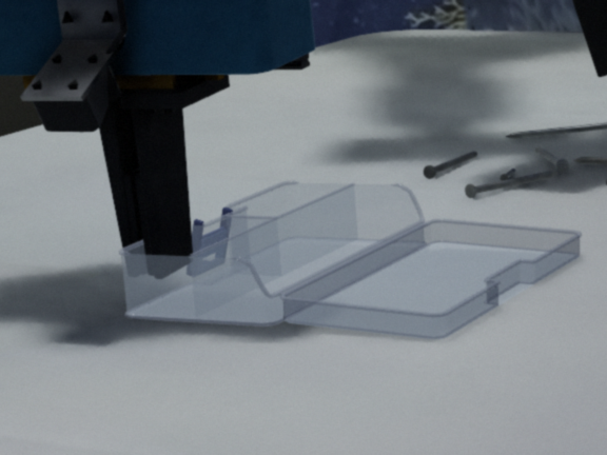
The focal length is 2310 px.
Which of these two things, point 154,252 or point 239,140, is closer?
point 154,252

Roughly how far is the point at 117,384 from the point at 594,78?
647 millimetres

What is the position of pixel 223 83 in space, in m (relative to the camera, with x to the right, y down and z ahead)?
(-0.031, -0.055, 0.888)

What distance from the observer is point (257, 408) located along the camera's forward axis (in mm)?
757

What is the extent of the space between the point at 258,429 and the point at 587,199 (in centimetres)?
34.8

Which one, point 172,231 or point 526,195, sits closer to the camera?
point 172,231

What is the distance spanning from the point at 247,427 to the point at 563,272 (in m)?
0.22

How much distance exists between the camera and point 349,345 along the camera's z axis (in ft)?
2.71

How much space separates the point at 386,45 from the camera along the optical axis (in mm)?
1584

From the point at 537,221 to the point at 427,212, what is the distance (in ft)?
0.19

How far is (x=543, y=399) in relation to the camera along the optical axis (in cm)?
74.5

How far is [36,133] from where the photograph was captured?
132.8 centimetres

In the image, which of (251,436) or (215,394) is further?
(215,394)

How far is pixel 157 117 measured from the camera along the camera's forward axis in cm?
88.3

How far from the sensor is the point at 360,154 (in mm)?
1191

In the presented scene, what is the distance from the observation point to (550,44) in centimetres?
153.3

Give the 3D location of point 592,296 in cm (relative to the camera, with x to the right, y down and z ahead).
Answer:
(10.9, 2.6, 87.1)
